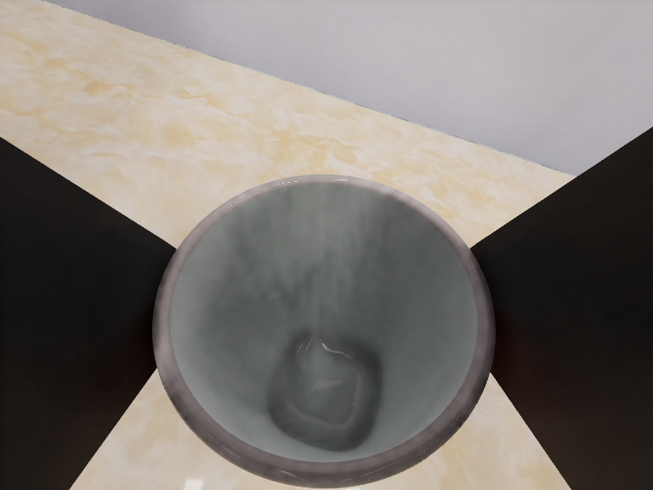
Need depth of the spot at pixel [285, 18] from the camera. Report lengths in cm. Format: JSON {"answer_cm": 30.5}
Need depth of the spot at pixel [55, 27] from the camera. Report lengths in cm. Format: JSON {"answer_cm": 27.3}
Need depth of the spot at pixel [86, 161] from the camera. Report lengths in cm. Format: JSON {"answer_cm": 21.7}
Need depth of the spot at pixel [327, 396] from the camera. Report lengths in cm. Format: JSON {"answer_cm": 12.9}
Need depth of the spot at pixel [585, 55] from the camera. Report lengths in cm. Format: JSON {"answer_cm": 31.4}
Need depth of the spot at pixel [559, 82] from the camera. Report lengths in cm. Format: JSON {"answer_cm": 33.8}
